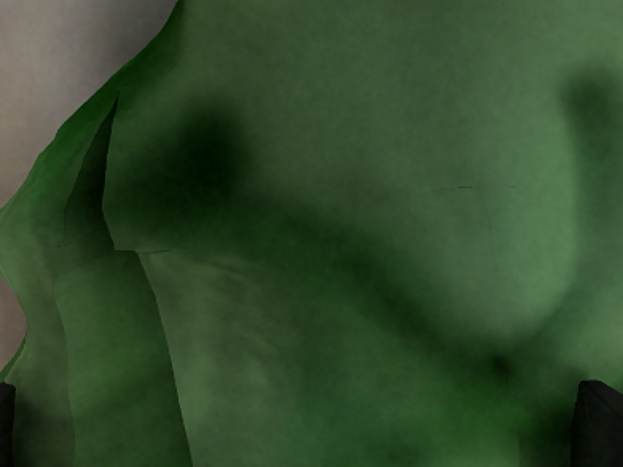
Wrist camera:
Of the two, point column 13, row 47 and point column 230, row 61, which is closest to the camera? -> Point column 230, row 61
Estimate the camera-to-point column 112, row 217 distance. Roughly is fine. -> 0.13 m
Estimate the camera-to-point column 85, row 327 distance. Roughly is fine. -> 0.13 m
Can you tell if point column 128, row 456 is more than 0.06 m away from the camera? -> Yes
